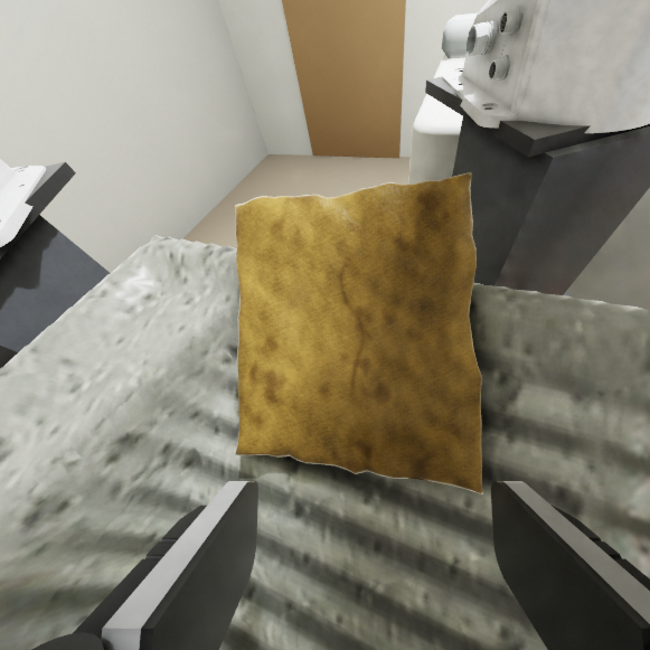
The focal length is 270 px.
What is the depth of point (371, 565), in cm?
12.7
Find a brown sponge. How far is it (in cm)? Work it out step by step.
Location: (391, 313)
Endpoints: (356, 191), (359, 473)
Span in pixels = √((359 − 356)² + (473 − 191)²) = 282 px
Physical span ≈ 12.8 cm
Depth = focal length × physical span / span in pixels = 270 × 12.8 / 282 = 12.3 cm
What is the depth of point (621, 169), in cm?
24.2
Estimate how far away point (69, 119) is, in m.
1.231
